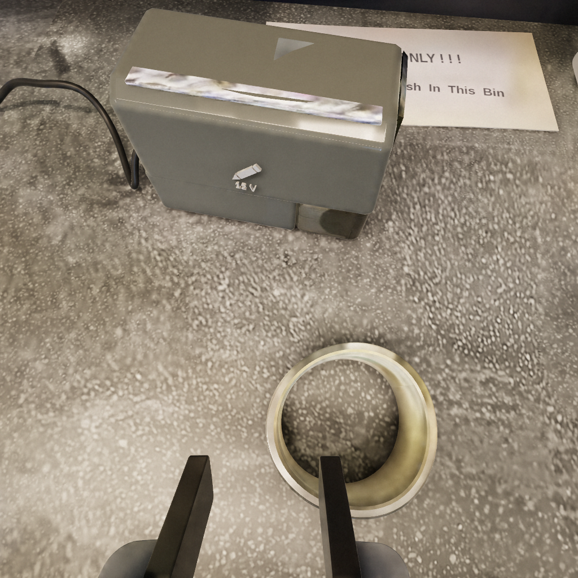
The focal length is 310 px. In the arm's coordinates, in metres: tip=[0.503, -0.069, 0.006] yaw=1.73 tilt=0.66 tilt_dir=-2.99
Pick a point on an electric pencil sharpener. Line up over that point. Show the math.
Electric pencil sharpener: pixel (214, 99)
Where the gripper would land: (270, 452)
Error right in the image ≈ -0.030 m
Error up in the image ≈ 0.169 m
Image right, in the arm's axes = (cos(yaw), sin(yaw)) = (cos(1.73), sin(1.73)) = (-0.159, 0.987)
Image up, in the arm's axes = (-sin(yaw), cos(yaw)) = (-0.987, -0.159)
Move = error right × image right + error up × image up = -0.030 × (-0.159, 0.987) + 0.169 × (-0.987, -0.159) = (-0.162, -0.056) m
Target = tip + move = (0.503, -0.069) + (-0.162, -0.056) = (0.341, -0.125) m
Length of the move = √((-0.162)² + (-0.056)²) = 0.171 m
Lined up already (within 0.02 m)? 0.171 ≥ 0.02, so no
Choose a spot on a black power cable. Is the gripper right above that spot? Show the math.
Black power cable: pixel (134, 184)
Where the gripper would land: (270, 452)
Error right in the image ≈ -0.113 m
Error up in the image ≈ 0.183 m
Image right, in the arm's axes = (cos(yaw), sin(yaw)) = (cos(1.73), sin(1.73)) = (-0.159, 0.987)
Image up, in the arm's axes = (-sin(yaw), cos(yaw)) = (-0.987, -0.159)
Move = error right × image right + error up × image up = -0.113 × (-0.159, 0.987) + 0.183 × (-0.987, -0.159) = (-0.163, -0.141) m
Target = tip + move = (0.503, -0.069) + (-0.163, -0.141) = (0.340, -0.210) m
Length of the move = √((-0.163)² + (-0.141)²) = 0.216 m
Lined up (within 0.02 m)? 0.216 ≥ 0.02, so no
